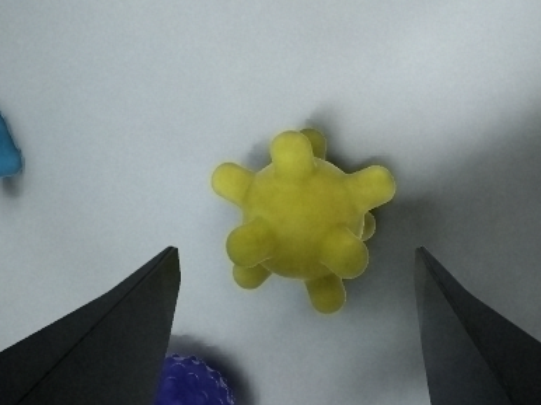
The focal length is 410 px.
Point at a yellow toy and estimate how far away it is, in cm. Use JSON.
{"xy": [330, 227], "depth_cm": 14.5}
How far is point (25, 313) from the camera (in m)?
0.328
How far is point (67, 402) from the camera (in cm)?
7.7
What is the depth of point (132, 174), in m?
0.233
